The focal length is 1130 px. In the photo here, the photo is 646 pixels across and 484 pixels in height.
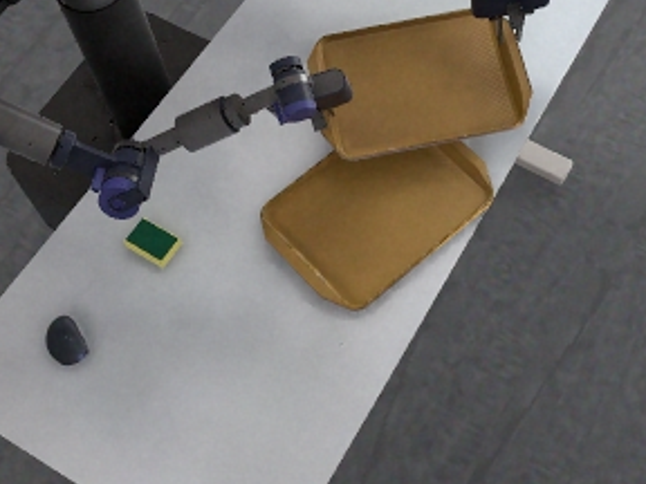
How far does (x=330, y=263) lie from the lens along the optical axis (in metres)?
2.230

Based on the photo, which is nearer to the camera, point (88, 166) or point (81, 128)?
point (88, 166)

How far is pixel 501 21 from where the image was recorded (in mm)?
2264

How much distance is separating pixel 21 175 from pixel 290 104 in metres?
1.116

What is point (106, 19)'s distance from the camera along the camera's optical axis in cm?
230.8

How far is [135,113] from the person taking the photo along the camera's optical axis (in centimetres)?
262.0

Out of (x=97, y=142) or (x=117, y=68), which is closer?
(x=117, y=68)

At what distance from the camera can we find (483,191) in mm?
2269

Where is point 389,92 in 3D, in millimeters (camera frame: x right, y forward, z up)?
(137, 2325, 308)

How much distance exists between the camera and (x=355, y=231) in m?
2.256

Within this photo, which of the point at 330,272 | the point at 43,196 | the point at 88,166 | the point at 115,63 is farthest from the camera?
the point at 43,196

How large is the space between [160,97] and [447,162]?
2.377 ft

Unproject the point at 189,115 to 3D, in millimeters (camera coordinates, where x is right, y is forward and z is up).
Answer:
(-237, 2016, 225)

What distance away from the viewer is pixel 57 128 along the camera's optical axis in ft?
6.525

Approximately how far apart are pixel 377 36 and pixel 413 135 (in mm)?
257

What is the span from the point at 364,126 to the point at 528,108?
333 millimetres

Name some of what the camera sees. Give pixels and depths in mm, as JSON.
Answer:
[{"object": "black computer mouse", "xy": [63, 343], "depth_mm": 2178}, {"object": "golden-brown tray", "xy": [404, 196], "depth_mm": 2282}]

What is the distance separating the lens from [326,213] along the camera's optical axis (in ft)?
7.483
